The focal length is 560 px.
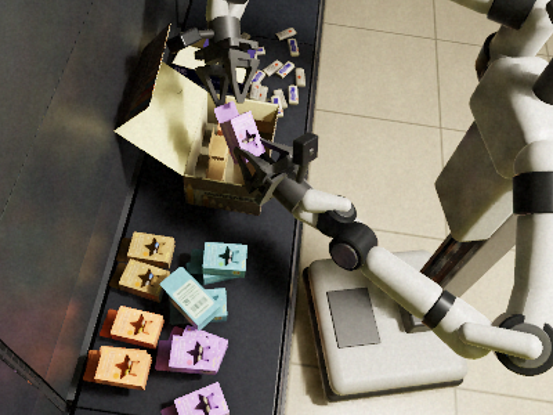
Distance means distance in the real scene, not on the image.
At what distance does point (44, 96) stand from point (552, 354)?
0.758 m

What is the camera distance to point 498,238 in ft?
4.483

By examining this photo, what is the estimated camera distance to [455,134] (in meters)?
2.642

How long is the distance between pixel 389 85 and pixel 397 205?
691 millimetres

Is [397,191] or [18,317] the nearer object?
[18,317]

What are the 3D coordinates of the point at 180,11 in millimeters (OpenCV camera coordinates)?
(-240, -488, 1372)

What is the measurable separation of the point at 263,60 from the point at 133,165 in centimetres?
42.5

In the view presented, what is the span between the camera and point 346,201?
90.5 cm

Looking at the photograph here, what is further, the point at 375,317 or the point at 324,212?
the point at 375,317

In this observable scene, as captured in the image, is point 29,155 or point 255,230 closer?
point 29,155

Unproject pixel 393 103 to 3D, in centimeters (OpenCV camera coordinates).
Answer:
(56.4, -50.5, 270.4)

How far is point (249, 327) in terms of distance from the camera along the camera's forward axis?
999 mm

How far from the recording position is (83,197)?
2.740ft

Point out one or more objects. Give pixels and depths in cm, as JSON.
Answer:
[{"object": "blue small box", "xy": [232, 264], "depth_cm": 98.7}, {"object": "purple small box", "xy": [241, 134], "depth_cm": 93.4}, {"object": "tan small box", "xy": [141, 278], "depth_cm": 102.2}, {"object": "orange small box", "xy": [108, 372], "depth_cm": 87.4}]

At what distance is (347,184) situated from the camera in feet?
8.006

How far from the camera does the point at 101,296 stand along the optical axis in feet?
3.278

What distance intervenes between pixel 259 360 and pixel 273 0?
92.8 centimetres

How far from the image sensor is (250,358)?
0.971 meters
